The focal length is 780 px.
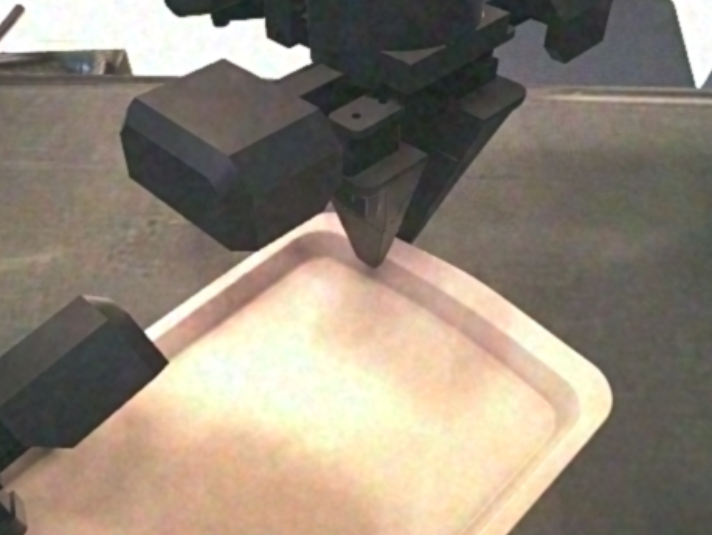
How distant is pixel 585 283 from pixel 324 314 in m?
0.25

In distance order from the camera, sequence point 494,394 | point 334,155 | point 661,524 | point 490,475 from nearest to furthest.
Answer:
point 334,155, point 490,475, point 494,394, point 661,524

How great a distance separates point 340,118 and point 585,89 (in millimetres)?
455

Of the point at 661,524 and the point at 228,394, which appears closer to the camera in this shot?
the point at 228,394

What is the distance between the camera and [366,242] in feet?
1.01

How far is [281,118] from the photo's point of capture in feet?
0.71

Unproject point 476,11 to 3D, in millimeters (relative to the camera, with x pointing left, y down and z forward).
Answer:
(-37, -78, 245)

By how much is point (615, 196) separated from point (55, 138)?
439 millimetres

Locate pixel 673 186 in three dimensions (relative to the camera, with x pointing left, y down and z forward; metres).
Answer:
(-0.220, -0.056, 0.562)

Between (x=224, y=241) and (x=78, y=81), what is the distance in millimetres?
546

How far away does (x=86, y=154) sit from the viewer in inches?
24.41

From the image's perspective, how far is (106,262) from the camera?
535 mm

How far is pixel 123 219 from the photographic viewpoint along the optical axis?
565 millimetres

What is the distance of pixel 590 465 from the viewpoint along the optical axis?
16.45 inches

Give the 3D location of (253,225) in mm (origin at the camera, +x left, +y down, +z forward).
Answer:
(28, -11, 212)

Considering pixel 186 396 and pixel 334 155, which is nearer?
pixel 334 155

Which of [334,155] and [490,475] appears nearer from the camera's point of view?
[334,155]

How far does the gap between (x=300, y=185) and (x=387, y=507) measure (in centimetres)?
11.3

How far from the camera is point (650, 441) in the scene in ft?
1.40

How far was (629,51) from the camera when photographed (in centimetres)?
124.7

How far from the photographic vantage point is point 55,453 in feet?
0.91

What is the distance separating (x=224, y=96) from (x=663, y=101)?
1.622 feet

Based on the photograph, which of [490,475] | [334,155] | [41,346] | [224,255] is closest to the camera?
[41,346]
